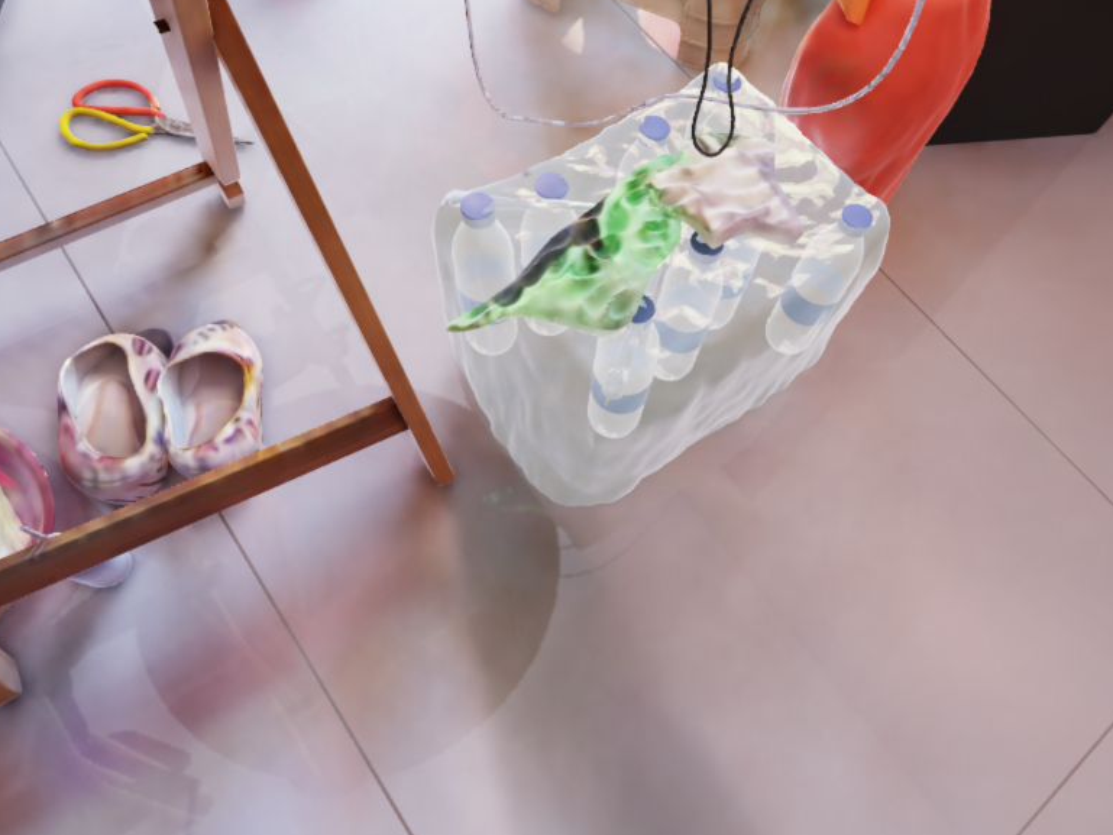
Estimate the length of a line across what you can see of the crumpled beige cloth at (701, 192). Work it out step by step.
Physical size ≈ 10.7 cm
Endpoints: (650, 194), (781, 189)
Size in pixels = √((781 − 650)² + (194 − 189)²) = 131 px
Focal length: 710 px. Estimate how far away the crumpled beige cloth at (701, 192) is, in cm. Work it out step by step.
Distance = focal length × physical size / size in pixels = 710 × 10.7 / 131 = 58.0 cm
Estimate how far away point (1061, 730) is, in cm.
67.1
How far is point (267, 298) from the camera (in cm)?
74.6
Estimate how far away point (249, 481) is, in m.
0.584
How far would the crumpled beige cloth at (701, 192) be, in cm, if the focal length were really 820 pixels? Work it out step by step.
Distance = focal length × physical size / size in pixels = 820 × 10.7 / 131 = 67.0 cm
